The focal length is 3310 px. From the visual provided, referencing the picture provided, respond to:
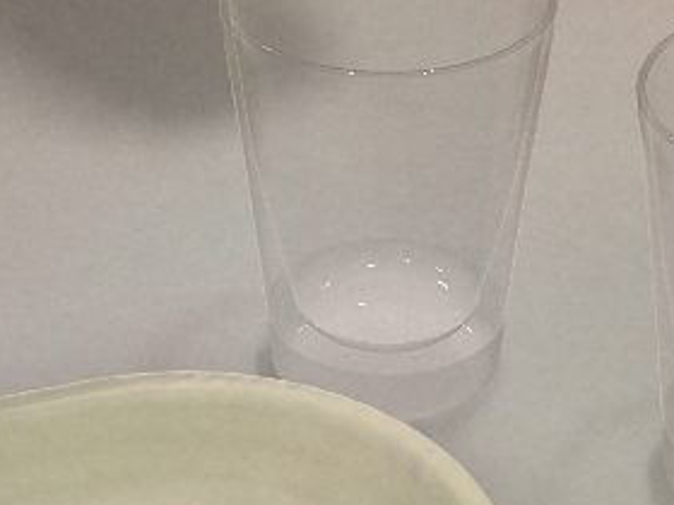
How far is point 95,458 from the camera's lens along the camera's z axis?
0.320 m

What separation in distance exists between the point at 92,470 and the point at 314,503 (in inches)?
0.86

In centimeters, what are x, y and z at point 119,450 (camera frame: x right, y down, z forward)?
(-2.1, 1.9, 32.1)

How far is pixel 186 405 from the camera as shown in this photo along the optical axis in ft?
1.053

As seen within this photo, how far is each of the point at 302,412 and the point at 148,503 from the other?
0.69 inches

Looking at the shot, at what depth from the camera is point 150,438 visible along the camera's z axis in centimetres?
32.1

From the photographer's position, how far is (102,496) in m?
0.320

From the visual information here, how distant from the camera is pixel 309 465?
319 millimetres

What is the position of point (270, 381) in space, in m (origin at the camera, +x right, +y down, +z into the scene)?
(-0.006, 0.013, 0.322)

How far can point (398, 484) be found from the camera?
31.3 centimetres

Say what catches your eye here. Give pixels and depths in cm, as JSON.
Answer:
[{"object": "clear shot glass", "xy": [364, 10], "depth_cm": 33.9}]

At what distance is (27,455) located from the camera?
31.9 centimetres

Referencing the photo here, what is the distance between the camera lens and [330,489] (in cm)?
31.8
